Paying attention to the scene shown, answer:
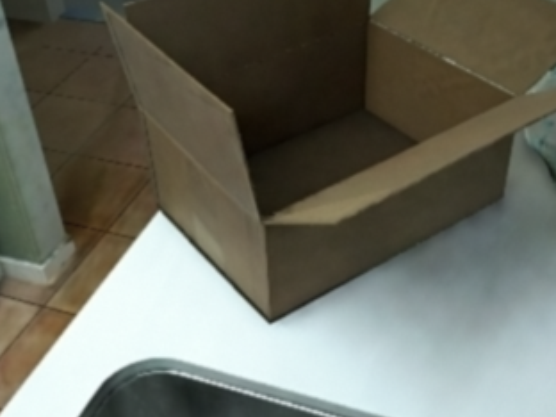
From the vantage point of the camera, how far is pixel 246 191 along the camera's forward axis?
35.62 inches

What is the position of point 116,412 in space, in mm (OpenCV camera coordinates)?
(-194, 245, 1001)

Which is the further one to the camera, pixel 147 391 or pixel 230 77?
pixel 230 77

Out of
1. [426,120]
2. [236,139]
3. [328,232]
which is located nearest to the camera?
[236,139]

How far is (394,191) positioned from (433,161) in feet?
0.299

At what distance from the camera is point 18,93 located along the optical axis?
218.2 cm

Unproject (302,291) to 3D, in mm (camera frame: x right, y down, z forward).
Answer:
(30, 102, 1032)

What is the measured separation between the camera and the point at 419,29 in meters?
1.231

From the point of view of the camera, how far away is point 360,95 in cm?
137.3

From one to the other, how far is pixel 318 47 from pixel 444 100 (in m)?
0.207

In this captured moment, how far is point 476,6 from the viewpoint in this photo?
3.984ft

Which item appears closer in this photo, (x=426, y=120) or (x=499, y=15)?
(x=499, y=15)

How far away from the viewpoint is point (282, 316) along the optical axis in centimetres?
103.4

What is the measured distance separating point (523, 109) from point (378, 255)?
26.1 centimetres

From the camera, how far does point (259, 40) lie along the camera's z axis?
46.63 inches

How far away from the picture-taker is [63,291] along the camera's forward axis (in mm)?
2424

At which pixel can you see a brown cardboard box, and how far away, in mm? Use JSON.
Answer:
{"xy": [351, 120], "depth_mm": 1370}

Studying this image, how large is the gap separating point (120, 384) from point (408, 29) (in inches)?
25.92
